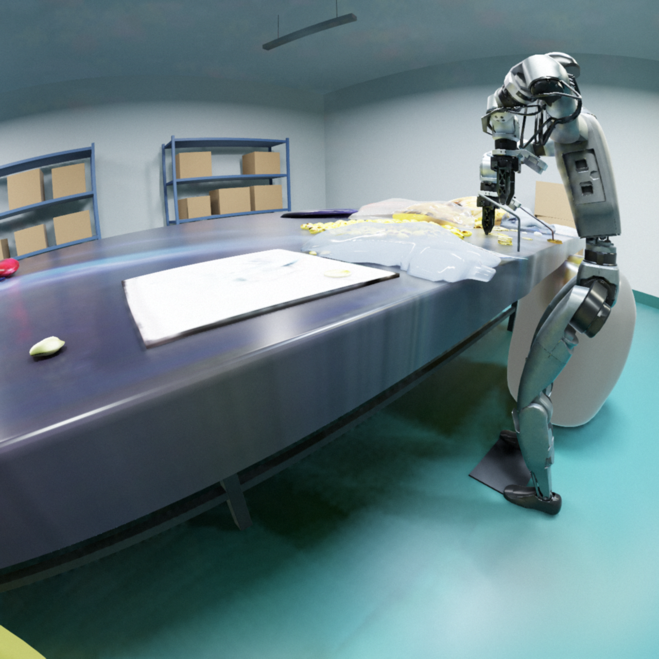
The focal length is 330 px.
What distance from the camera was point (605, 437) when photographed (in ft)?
3.264

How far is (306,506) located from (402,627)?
1.515 feet

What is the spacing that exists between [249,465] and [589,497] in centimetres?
118.4

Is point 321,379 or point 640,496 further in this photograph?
point 640,496

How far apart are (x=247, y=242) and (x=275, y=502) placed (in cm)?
75.1

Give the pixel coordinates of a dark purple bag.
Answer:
[334, 213]

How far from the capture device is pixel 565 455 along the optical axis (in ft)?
3.157

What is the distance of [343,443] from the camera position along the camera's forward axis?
1154 millimetres

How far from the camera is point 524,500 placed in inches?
31.06

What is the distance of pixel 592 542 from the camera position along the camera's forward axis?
23.71 inches

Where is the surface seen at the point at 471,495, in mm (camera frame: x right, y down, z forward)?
(447, 522, 880)

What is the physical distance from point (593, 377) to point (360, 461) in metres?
0.920

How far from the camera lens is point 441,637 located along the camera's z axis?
47.8 centimetres

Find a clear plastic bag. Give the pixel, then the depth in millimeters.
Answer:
(409, 246), 381 millimeters

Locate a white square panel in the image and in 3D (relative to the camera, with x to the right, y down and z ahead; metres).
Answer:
(188, 312), at (-0.105, -0.013, 0.229)

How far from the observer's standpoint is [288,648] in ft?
1.564

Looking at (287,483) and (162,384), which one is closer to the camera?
(162,384)

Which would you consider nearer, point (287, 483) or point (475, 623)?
point (475, 623)

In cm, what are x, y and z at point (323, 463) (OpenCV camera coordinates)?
(-2.2, 45.6, 106.0)

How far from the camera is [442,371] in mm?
1604
